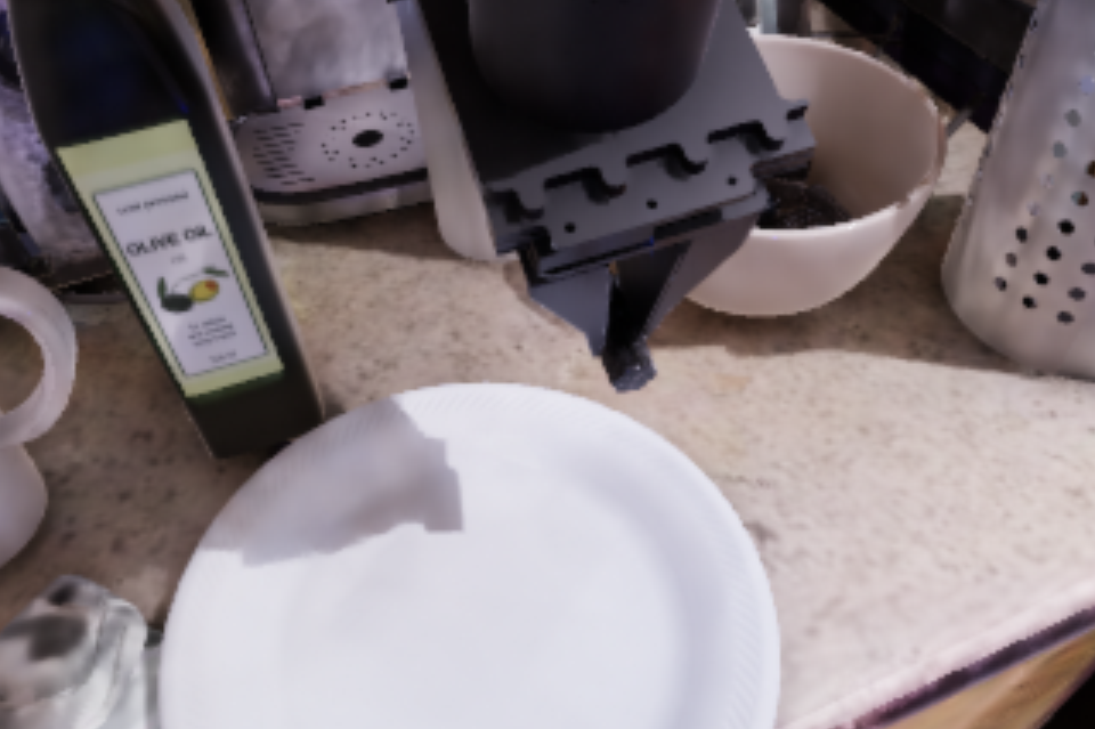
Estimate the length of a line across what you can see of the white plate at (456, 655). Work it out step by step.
True span: about 21.5 cm
Edges: (157, 677), (779, 677)
Span in the image = 779 - 157 = 622 px
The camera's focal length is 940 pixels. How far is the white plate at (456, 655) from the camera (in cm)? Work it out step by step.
Distance = focal length * true span / span in the image = 940 * 21.5 / 622 = 32.5 cm
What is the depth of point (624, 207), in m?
0.217
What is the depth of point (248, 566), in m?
0.360
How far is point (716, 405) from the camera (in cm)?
42.4
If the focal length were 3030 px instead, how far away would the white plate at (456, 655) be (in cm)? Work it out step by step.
Distance = focal length * true span / span in the image = 3030 * 21.5 / 622 = 104.7 cm
